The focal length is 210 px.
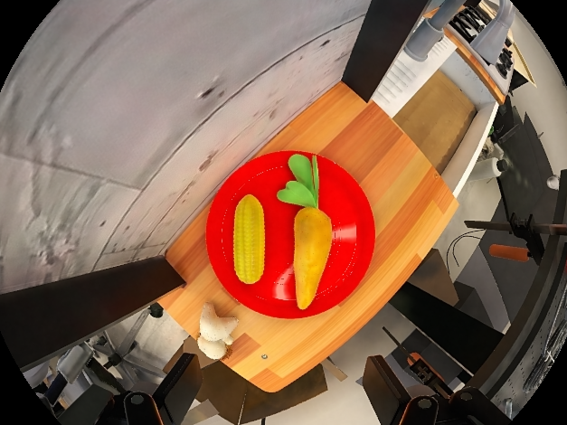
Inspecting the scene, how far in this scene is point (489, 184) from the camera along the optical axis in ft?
2.598

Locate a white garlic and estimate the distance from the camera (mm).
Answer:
[211, 333], 195 mm

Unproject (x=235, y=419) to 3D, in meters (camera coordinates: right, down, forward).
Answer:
(-0.161, 0.687, 0.456)

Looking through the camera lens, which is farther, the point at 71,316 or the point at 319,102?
the point at 319,102

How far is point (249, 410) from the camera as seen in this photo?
497 millimetres

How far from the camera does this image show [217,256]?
8.85 inches

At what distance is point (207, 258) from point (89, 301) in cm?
14.7

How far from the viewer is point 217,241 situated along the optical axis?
22.9cm

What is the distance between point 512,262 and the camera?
77.8 centimetres

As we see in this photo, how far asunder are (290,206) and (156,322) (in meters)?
1.004

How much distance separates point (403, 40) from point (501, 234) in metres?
1.393

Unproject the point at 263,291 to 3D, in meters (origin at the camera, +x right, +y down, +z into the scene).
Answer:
(-0.023, 0.091, 0.232)

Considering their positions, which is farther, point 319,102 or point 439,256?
point 439,256

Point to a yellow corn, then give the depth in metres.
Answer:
(243, 243), 0.201 metres

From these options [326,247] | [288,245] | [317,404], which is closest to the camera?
[326,247]

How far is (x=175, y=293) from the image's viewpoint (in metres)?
0.235

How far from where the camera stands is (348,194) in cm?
23.3

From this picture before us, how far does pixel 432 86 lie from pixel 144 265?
60.6cm

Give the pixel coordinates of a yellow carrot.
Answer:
(318, 232)

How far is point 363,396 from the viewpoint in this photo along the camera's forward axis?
78.8 centimetres
